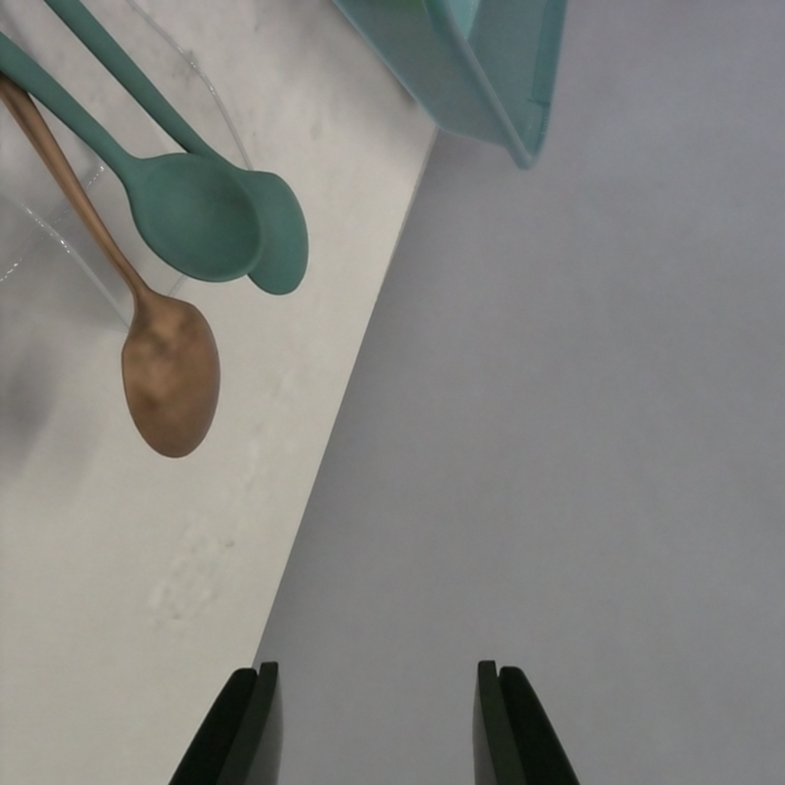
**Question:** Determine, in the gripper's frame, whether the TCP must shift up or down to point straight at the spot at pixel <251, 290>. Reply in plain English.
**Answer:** To aim directly at the spot at pixel <251, 290>, the end effector must shift, in its own frame, up.

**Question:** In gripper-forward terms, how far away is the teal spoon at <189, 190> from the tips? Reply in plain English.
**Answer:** The forward distance from the fingertips along the tool axis to the teal spoon at <189, 190> is 13.6cm.

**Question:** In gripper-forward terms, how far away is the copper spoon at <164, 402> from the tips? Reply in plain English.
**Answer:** The forward distance from the fingertips along the tool axis to the copper spoon at <164, 402> is 10.2cm.

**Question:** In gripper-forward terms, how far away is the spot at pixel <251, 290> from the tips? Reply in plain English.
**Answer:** The forward distance from the fingertips along the tool axis to the spot at pixel <251, 290> is 27.8cm.

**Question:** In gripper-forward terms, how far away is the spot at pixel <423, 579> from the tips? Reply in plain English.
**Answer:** The forward distance from the fingertips along the tool axis to the spot at pixel <423, 579> is 31.5cm.

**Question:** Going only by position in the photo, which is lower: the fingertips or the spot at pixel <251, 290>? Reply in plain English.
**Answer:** The fingertips are lower in the photo.

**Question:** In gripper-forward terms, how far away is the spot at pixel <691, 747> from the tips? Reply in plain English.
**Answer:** The forward distance from the fingertips along the tool axis to the spot at pixel <691, 747> is 21.8cm.

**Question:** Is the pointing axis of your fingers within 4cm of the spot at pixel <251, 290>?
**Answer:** No.

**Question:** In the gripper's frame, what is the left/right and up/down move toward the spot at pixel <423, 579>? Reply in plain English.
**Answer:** Aligning the claw with the spot at pixel <423, 579> in the tool frame takes 2.4cm to the right and 16.5cm down.

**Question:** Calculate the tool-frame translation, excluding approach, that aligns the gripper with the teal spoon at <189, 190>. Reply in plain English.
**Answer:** To center the teal spoon at <189, 190> on the tool axis, the gripper moves 6.3cm to the left and 9.1cm up.

